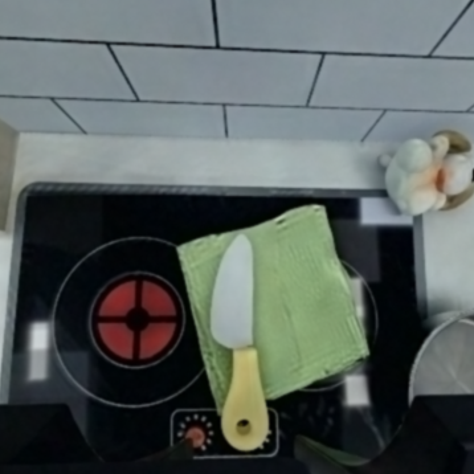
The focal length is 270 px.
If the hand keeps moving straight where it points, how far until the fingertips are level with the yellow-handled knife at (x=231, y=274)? 0.055 m
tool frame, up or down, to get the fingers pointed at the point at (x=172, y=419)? down
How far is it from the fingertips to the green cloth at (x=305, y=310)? 0.081 m
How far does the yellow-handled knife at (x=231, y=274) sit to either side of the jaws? 0.007 m to the left
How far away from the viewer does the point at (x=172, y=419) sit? 0.172 m
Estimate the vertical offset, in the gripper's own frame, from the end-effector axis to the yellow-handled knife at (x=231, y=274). 0.074 m up
